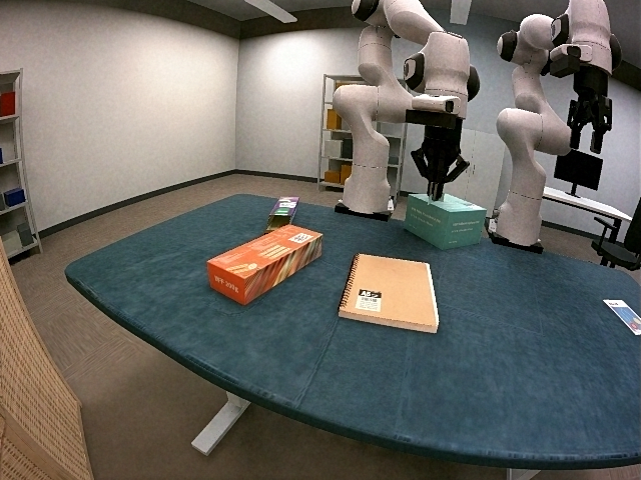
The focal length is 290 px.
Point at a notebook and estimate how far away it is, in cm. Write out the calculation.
Position in the image: (376, 293)
Edge pixels: (346, 284), (435, 299)
Apparent size = sqrt((435 - 346)**2 + (299 - 284)**2) = 90 px
True size ~ 15.5 cm
Depth = focal length * true size / apparent size = 290 * 15.5 / 90 = 49.9 cm
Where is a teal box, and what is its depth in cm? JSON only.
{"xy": [422, 218], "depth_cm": 73.0}
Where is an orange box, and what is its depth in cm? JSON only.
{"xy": [272, 261], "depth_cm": 46.8}
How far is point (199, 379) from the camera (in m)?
1.082
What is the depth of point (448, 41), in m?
0.404
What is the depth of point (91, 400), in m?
0.824
